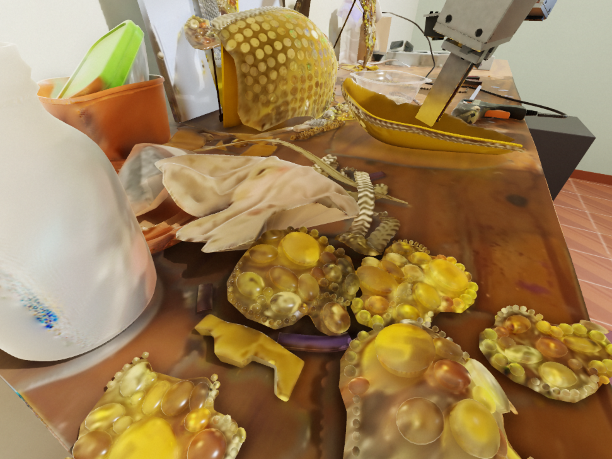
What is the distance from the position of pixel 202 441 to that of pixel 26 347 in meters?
0.089

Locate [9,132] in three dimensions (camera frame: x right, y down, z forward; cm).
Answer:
(-9.9, -3.2, 9.3)

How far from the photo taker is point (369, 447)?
3.83 inches

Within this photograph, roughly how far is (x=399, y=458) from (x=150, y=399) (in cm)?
10.2

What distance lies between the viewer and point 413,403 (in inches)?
3.85

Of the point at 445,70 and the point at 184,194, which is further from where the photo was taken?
the point at 445,70

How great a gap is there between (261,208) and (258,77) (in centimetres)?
24.5

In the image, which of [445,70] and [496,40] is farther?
[445,70]

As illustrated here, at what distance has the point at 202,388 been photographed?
0.120m

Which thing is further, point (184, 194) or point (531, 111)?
point (531, 111)

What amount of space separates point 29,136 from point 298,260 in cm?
12.6

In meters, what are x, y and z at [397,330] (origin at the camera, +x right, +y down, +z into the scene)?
(0.042, 0.047, 0.126)

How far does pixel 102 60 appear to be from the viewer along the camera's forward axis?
0.285 meters

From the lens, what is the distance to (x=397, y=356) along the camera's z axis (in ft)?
0.363

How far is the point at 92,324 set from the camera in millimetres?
129

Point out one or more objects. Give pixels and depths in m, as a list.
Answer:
- grey power strip (407, 53): 0.909 m
- curved yellow shell (384, 127): 0.306 m
- applique (282, 289): 0.156 m
- beige rag (257, 190): 0.209 m

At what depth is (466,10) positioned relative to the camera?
211 millimetres

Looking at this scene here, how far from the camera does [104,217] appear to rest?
0.118m
